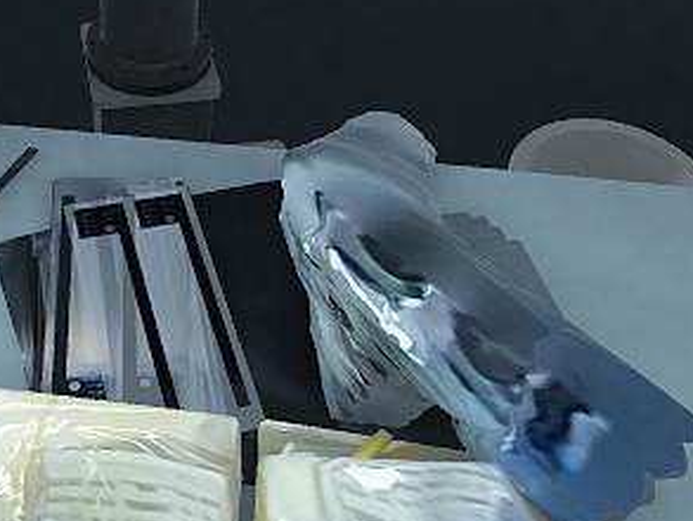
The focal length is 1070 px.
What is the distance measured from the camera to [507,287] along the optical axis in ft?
2.505

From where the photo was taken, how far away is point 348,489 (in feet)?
2.110

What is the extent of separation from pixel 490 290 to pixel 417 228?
0.069 m

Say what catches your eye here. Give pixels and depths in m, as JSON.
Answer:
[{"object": "clear striped sheet", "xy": [147, 247], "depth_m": 0.884}]

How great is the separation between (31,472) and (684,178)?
1306 millimetres

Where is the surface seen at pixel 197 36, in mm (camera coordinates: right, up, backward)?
(-162, 242, -1140)

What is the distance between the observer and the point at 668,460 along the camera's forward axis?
69.6 cm

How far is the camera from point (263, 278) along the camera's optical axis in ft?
2.950

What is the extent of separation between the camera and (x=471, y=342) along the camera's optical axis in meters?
0.715

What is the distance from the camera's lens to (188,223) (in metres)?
0.906

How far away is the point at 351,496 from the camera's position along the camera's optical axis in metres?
0.641

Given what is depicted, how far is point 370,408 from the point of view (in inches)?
31.62

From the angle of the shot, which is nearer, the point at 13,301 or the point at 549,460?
the point at 549,460

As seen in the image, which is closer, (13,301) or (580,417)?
(580,417)

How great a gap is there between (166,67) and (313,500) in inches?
23.57

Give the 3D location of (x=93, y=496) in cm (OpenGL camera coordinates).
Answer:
(-14.9, -13.7, -64.1)

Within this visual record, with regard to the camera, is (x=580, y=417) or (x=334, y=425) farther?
(x=334, y=425)

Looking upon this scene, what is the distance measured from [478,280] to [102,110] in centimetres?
53.5
